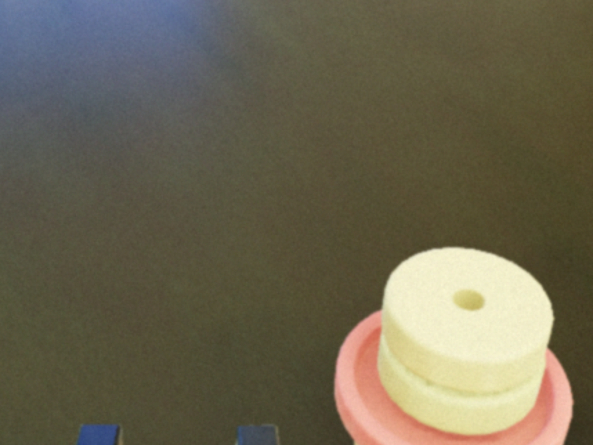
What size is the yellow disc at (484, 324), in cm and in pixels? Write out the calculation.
Physical size: about 3.6 cm
Edges: (383, 299), (548, 341)
Size in the image = sqrt((548 - 383)^2 + (341 - 299)^2) = 170 px
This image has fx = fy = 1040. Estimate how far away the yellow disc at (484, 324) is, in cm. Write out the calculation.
Distance from the camera = focal length * physical size / size in the image = 1040 * 3.6 / 170 = 22.0 cm
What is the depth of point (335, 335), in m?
0.338
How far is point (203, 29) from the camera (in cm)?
50.7
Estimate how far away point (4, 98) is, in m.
0.455
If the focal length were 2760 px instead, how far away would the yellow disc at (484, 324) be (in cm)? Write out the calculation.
Distance from the camera = focal length * physical size / size in the image = 2760 * 3.6 / 170 = 58.4 cm
